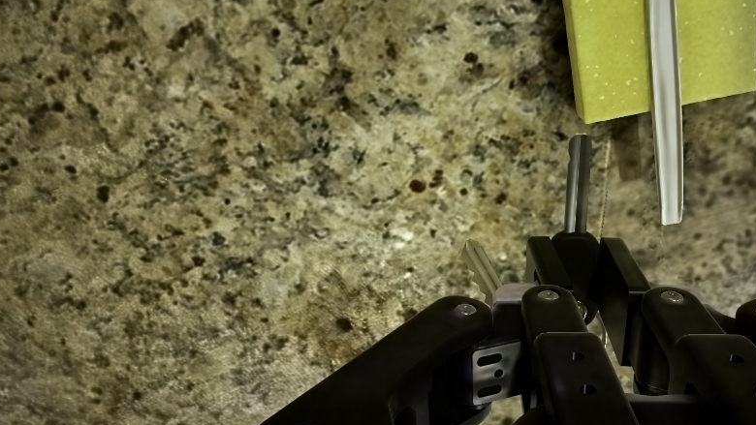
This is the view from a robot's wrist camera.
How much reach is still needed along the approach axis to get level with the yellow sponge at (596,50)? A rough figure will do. 7 cm
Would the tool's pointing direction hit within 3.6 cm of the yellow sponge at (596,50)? No
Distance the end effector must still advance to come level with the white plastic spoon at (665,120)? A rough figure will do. 7 cm
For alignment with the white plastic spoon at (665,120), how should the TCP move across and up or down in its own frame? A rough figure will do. 5 cm to the right, 3 cm up
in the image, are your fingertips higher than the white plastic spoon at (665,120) No
